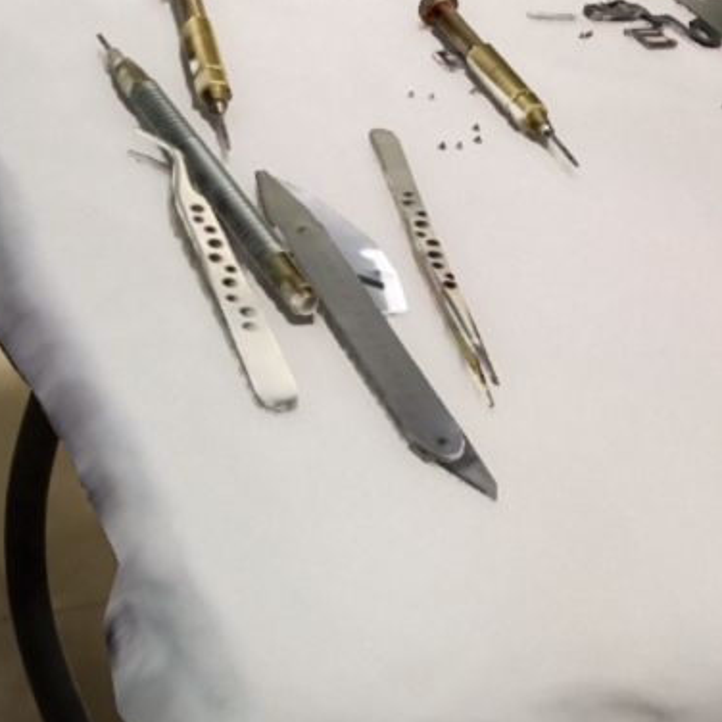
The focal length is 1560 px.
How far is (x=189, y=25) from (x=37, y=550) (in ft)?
0.735

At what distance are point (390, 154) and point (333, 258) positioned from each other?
0.228 feet

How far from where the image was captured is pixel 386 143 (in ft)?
1.594

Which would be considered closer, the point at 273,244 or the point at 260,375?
the point at 260,375

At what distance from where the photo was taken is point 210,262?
407 millimetres

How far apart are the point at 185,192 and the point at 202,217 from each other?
0.012m

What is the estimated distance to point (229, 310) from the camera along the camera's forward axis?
1.289 feet

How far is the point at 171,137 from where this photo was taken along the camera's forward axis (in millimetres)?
454

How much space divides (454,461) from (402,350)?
0.041 m

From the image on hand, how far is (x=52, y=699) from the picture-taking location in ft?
1.911

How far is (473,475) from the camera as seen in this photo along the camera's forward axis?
0.363 m

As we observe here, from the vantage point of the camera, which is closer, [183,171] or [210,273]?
[210,273]

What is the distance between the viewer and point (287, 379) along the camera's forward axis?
0.376 metres

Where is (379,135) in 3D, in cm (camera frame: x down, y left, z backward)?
(-7.1, -0.6, -49.0)

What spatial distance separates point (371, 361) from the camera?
389 millimetres

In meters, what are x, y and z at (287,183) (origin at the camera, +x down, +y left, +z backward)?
(-0.052, 0.022, -0.457)
